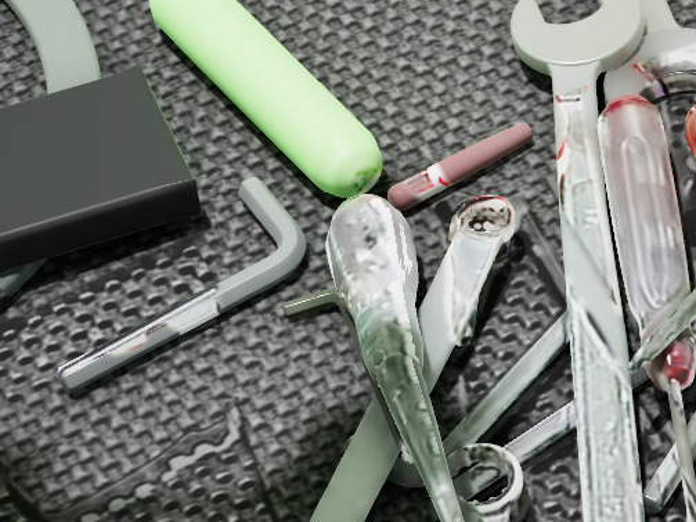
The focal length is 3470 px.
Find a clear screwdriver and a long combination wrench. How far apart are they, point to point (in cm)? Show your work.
Clear screwdriver: pixel (648, 294), depth ≈ 74.1 cm
Long combination wrench: pixel (615, 475), depth ≈ 71.4 cm
Gap across the image ≈ 3.7 cm
Depth gap = 74.1 - 71.4 = 2.7 cm
Straight-line distance = sqrt(gap across the image^2 + depth gap^2) = sqrt(3.7^2 + 2.7^2) = 4.6 cm
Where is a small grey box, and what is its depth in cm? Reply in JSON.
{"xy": [60, 176], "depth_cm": 78.7}
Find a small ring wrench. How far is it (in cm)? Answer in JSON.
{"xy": [461, 255], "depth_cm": 76.4}
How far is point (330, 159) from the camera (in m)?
0.79
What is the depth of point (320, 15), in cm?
84.4
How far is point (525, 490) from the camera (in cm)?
72.5
